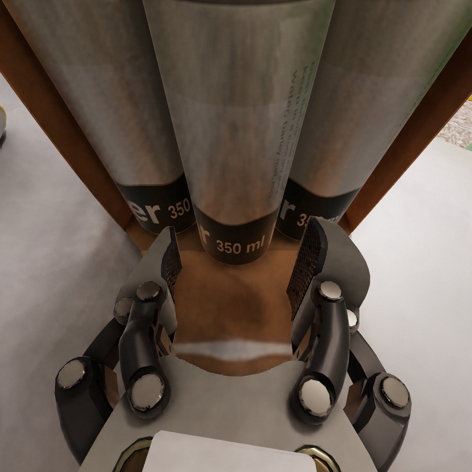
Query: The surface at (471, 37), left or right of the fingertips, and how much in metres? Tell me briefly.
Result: Approximately 0.099 metres to the right.
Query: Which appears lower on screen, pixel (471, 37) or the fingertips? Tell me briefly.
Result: In the photo, the fingertips appear lower than pixel (471, 37).
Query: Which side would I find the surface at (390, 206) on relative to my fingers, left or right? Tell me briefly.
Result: I'm going with right.
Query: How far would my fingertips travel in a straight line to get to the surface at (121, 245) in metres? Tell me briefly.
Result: The surface at (121, 245) is 0.113 metres away.
